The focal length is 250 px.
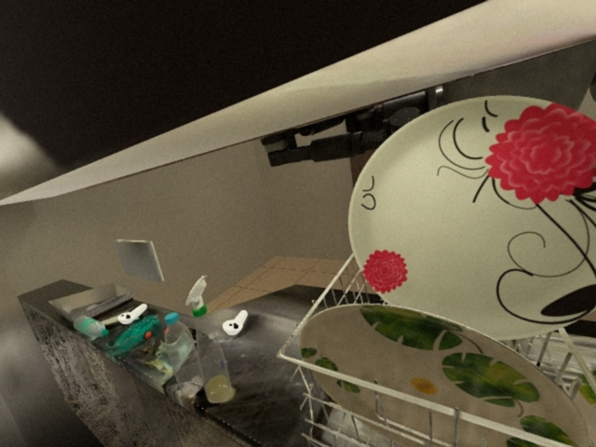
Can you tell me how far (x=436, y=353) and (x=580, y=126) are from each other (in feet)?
0.97

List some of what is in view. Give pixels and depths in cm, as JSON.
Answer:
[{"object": "white plate", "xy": [442, 200], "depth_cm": 36.0}, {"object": "rectangular wall panel", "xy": [143, 262], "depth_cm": 49.8}, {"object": "spray bottle", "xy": [207, 341], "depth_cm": 55.1}, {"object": "clear bottle", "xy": [181, 364], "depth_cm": 58.5}, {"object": "wire dish rack", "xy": [546, 440], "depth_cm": 24.5}]

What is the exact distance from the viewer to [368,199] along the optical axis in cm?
38.3

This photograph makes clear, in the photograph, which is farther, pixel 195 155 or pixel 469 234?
pixel 195 155

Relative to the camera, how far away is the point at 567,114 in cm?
30.6

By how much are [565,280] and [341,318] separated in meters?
0.27

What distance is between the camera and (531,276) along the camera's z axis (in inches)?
13.42

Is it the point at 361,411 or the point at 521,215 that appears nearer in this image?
the point at 521,215

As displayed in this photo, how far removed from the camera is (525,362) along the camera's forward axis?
0.24 m

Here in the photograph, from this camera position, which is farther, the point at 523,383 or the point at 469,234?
the point at 469,234

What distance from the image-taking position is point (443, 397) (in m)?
0.33

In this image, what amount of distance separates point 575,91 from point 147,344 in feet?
4.43

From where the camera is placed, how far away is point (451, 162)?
0.35m

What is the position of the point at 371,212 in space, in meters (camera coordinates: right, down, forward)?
(0.104, -0.016, 0.386)

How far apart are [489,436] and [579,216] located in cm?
28.5

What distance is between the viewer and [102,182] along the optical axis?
114.5 cm

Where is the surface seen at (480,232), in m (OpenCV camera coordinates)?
(0.232, 0.011, 0.351)

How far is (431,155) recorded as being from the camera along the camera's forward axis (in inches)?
14.11
